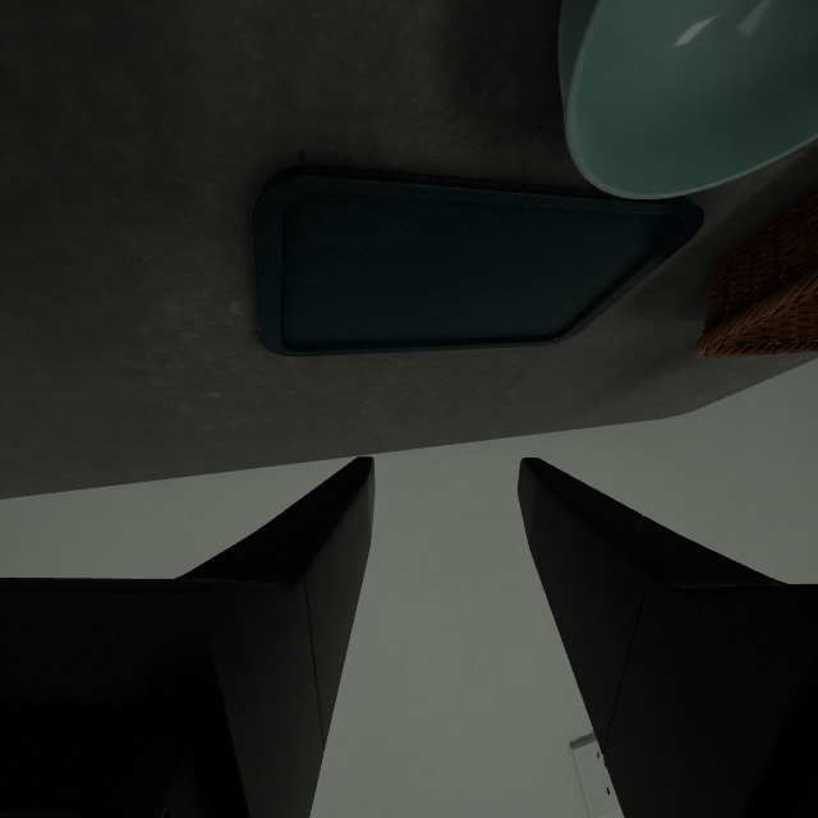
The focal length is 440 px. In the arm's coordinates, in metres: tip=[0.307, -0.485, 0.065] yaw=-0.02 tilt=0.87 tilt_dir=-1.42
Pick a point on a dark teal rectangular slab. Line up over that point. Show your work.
Dark teal rectangular slab: at (311, 251)
Spot straight below the gripper: (354, 60)
Error right in the image ≈ -0.035 m
Error up in the image ≈ -0.087 m
Image right, in the arm's axes = (cos(yaw), sin(yaw)) = (cos(-0.02), sin(-0.02)) = (1.000, -0.020)
Image up, in the arm's axes = (-sin(yaw), cos(yaw)) = (0.020, 1.000)
Move = error right · image right + error up · image up = -0.035 · (1.000, -0.020) + (-0.087) · (0.020, 1.000) = (-0.037, -0.086) m
New position = tip + move = (0.307, -0.485) + (-0.037, -0.086) = (0.270, -0.571) m
Length of the move = √((-0.037)² + (-0.086)²) = 0.094 m
Lined up to begin with (within 0.02 m)? 0.094 ≥ 0.02, so no
